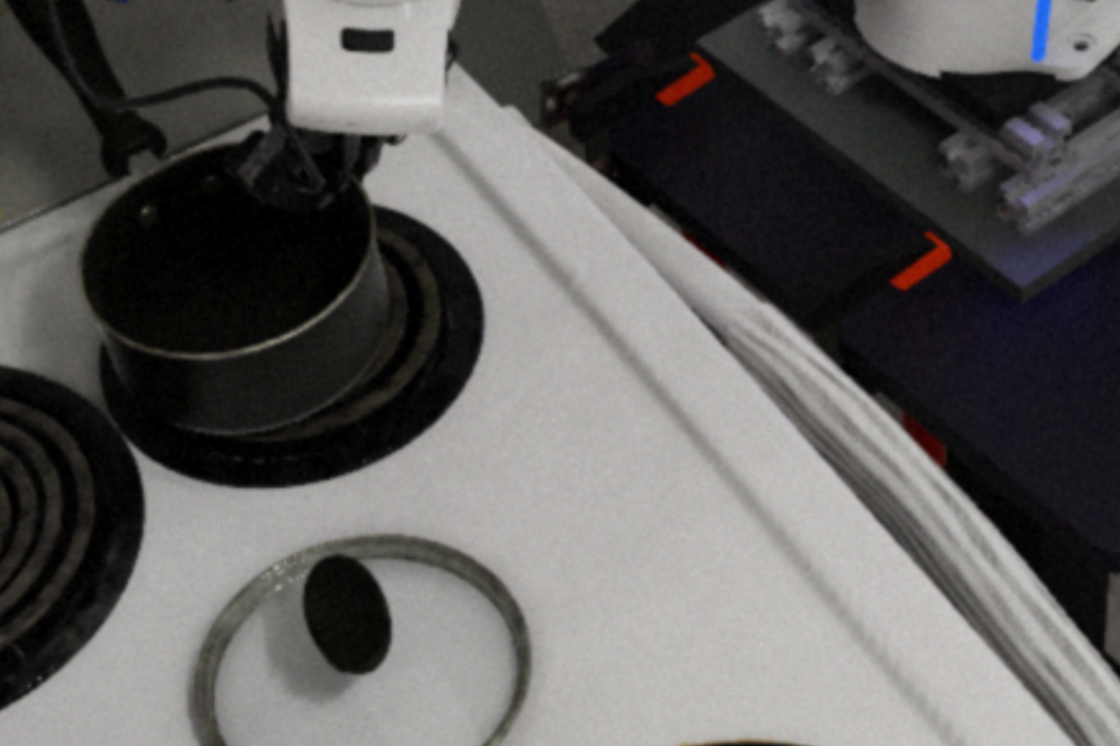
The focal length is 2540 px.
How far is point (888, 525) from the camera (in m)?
1.24
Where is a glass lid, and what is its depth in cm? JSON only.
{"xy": [308, 703], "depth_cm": 108.4}
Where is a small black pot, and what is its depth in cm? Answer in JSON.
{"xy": [198, 310], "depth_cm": 124.2}
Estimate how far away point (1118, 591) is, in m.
2.20
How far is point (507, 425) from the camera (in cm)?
120.5
